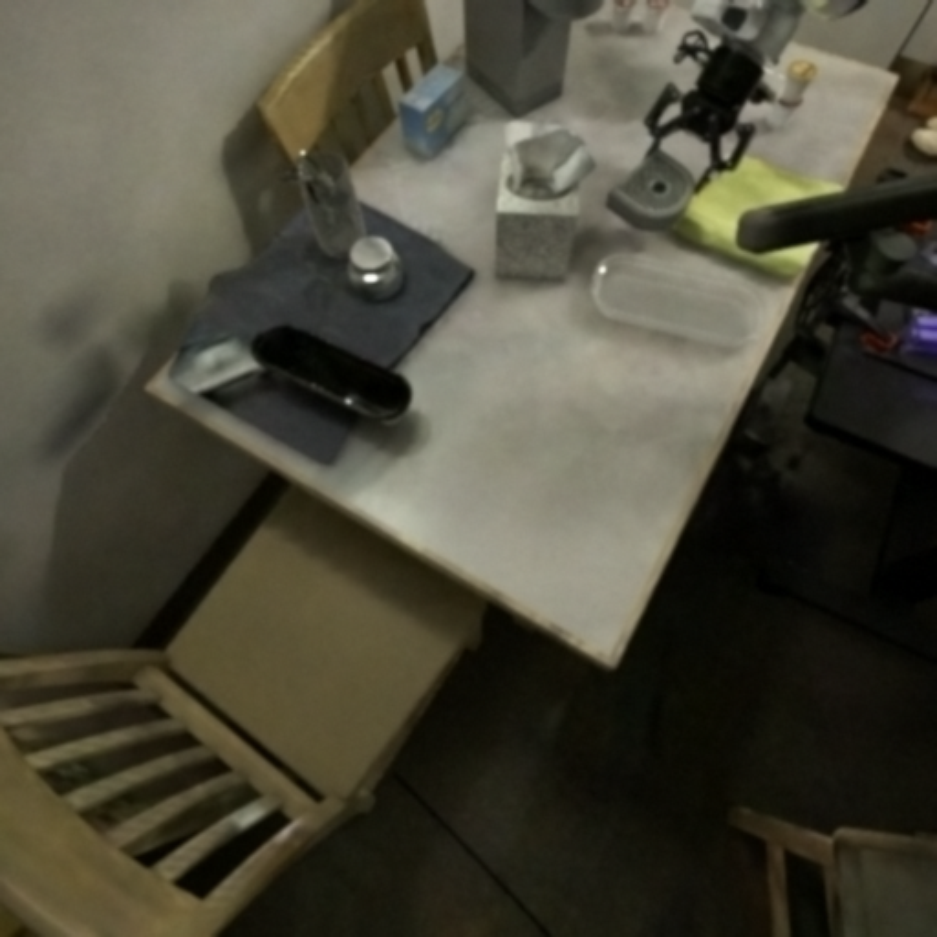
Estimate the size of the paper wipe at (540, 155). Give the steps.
True span ≈ 12.5 cm
Edges: (507, 151), (594, 162)
Apparent span = √((594 - 507)² + (162 - 151)²) = 88 px
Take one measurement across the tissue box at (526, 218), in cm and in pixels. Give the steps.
True span ≈ 11.0 cm
Edges: (496, 215), (576, 223)
Apparent span = √((576 - 496)² + (223 - 215)²) = 80 px
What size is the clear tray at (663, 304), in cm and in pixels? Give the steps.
True span ≈ 25.4 cm
Edges: (593, 281), (766, 320)
Apparent span = √((766 - 593)² + (320 - 281)²) = 177 px
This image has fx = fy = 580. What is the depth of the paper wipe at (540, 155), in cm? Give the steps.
Distance = focal length · true span / apparent span = 580 · 12.5 / 88 = 82.4 cm
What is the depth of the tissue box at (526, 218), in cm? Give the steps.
Distance = focal length · true span / apparent span = 580 · 11.0 / 80 = 79.8 cm
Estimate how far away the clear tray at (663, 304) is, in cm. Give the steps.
Distance = focal length · true span / apparent span = 580 · 25.4 / 177 = 83.2 cm
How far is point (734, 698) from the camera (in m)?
1.347
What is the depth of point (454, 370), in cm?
83.7
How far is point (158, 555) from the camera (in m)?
1.266
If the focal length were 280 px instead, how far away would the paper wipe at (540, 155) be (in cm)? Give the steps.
Distance = focal length · true span / apparent span = 280 · 12.5 / 88 = 39.8 cm
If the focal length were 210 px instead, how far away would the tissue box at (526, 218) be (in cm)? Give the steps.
Distance = focal length · true span / apparent span = 210 · 11.0 / 80 = 28.9 cm
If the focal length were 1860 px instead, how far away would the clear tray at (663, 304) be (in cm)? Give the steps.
Distance = focal length · true span / apparent span = 1860 · 25.4 / 177 = 266.9 cm
